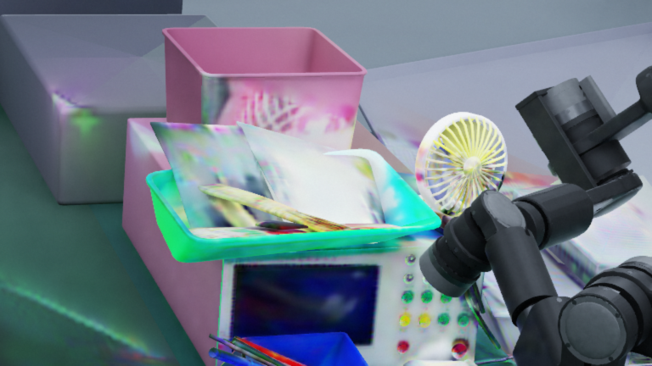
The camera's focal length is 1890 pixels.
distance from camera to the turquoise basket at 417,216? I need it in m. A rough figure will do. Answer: 2.1 meters.
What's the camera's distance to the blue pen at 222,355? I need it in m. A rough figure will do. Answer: 1.9 meters.
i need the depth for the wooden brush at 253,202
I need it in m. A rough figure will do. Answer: 2.0 meters.
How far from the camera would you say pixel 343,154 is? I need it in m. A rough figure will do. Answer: 2.2 meters.
